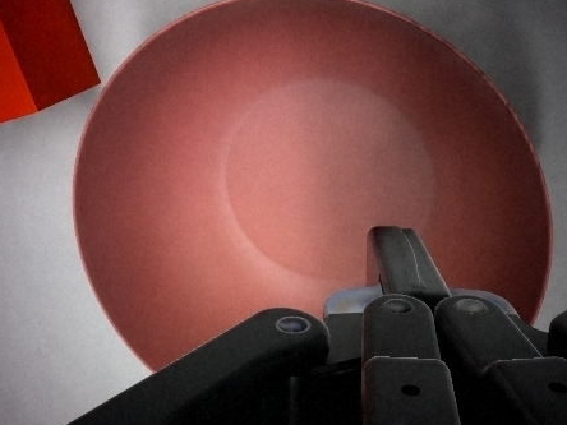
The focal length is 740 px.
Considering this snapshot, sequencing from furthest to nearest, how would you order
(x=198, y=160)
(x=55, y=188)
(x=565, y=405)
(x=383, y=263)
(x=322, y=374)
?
(x=55, y=188) > (x=198, y=160) > (x=383, y=263) > (x=322, y=374) > (x=565, y=405)

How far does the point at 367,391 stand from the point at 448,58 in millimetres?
173

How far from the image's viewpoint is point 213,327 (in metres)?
0.322

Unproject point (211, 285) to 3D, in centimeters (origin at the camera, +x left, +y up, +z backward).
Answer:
(3.2, -3.2, -32.8)

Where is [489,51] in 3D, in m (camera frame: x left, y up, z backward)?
(-0.079, 0.062, -0.283)

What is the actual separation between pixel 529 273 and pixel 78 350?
23.5 centimetres

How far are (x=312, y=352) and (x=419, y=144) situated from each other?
196 mm

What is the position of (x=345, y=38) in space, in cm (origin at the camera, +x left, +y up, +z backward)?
(-2.3, 6.5, -27.8)

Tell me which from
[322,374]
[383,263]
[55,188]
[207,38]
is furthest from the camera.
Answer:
[55,188]

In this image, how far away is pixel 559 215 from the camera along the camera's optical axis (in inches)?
11.81

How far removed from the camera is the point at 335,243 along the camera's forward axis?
32.2cm

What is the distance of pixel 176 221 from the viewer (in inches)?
12.67

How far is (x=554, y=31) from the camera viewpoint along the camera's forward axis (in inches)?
10.83

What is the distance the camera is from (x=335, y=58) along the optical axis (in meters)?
0.289

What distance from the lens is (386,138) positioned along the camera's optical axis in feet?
0.984

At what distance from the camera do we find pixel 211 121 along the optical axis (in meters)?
0.310

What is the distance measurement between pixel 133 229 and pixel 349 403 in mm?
200

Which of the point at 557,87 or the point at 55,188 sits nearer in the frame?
the point at 557,87

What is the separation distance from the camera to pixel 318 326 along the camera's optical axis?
0.393 feet

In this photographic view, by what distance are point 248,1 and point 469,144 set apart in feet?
0.339

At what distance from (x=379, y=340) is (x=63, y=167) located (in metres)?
0.261

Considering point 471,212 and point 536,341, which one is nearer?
point 536,341

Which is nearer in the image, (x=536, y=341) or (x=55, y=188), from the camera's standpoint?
(x=536, y=341)
